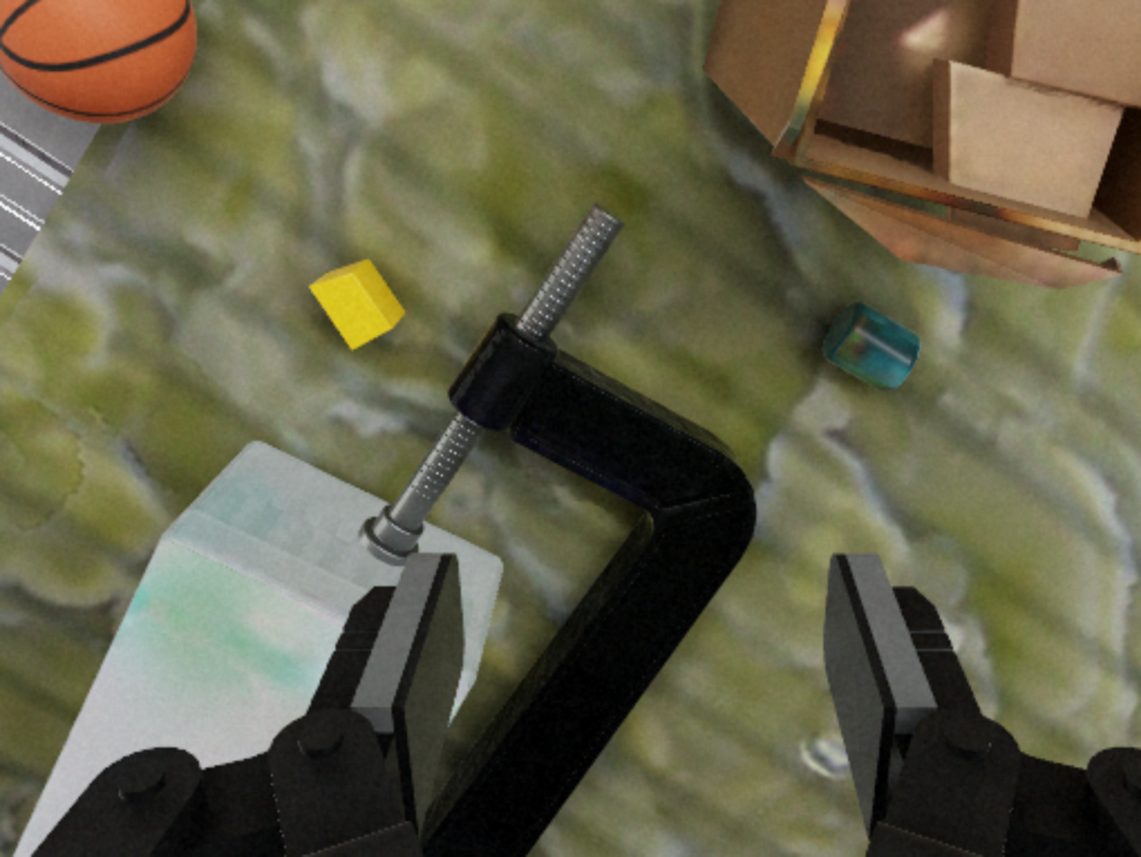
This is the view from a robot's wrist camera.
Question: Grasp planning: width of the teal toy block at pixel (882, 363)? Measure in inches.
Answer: The real-world width of the teal toy block at pixel (882, 363) is close to 0.9in.

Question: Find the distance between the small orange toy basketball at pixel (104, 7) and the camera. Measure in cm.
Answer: From the lens, the small orange toy basketball at pixel (104, 7) is about 31.3cm away.

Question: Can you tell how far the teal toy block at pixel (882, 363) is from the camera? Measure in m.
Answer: The teal toy block at pixel (882, 363) is at a depth of 0.381m.

